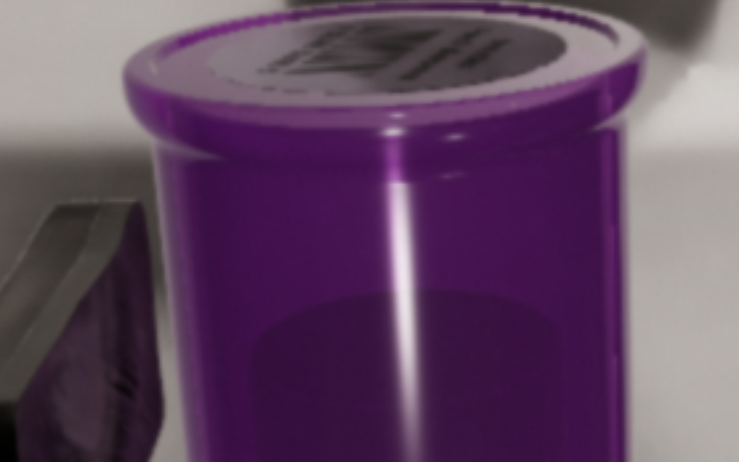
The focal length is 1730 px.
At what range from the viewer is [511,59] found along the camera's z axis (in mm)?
149

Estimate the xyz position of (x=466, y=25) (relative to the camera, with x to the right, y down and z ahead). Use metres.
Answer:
(0.009, -0.020, 0.164)

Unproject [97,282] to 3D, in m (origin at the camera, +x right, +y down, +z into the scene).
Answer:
(-0.020, 0.004, 0.131)

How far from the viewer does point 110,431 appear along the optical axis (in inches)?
5.24

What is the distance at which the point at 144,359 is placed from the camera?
0.476 ft

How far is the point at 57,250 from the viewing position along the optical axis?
13.7 centimetres

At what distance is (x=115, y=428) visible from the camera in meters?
0.13

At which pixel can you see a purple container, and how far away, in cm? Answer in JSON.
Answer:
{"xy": [487, 301], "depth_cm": 14.0}

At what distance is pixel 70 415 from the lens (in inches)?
5.01

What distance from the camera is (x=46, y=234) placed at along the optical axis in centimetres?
13.9

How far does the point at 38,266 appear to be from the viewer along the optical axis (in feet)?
0.44
